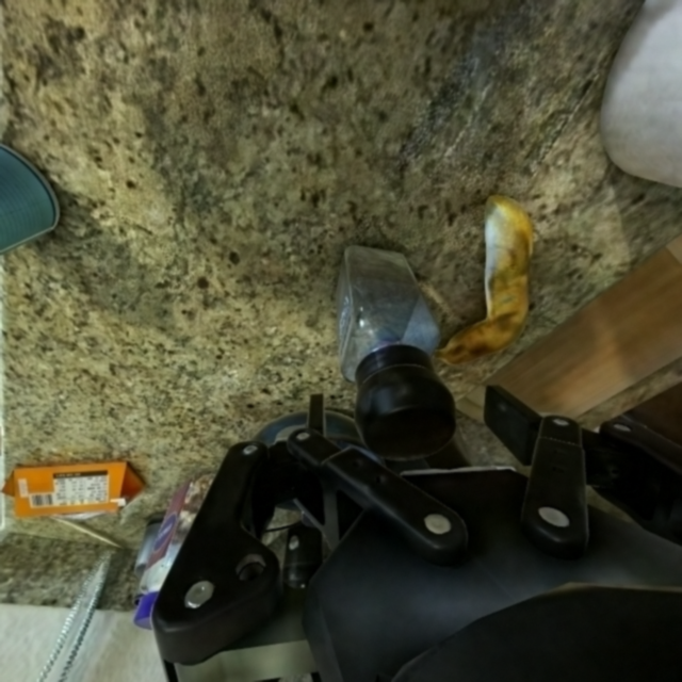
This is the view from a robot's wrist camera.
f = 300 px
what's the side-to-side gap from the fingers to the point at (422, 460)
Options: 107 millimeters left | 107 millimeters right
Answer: 107 millimeters right
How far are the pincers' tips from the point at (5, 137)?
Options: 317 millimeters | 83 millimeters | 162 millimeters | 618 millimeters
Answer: 317 millimeters
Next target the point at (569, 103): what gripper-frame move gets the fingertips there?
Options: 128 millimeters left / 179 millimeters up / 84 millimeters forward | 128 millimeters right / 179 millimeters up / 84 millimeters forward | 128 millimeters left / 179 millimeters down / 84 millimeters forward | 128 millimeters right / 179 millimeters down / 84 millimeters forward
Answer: 128 millimeters right / 179 millimeters up / 84 millimeters forward
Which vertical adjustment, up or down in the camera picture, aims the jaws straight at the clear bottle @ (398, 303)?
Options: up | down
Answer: up
